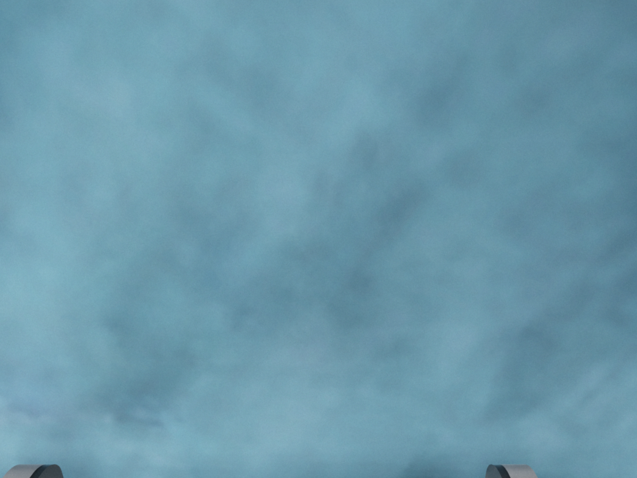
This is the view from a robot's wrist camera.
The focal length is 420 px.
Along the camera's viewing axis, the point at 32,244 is 89 mm out.
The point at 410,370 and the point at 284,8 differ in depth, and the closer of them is the point at 284,8.
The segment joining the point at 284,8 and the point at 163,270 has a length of 58 mm.
